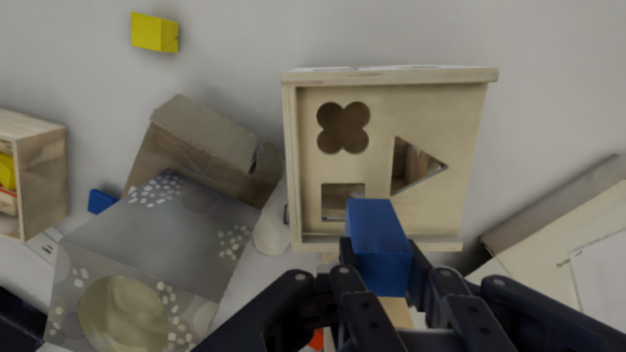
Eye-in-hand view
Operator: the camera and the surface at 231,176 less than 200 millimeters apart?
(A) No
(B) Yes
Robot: (A)
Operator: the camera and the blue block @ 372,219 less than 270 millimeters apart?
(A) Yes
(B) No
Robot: (A)
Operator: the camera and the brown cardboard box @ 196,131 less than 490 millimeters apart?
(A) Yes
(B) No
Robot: (A)
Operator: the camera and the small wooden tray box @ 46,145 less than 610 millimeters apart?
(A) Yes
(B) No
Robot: (A)
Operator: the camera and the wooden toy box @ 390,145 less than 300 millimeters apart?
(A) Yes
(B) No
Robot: (A)
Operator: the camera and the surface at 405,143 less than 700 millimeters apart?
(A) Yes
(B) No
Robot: (A)
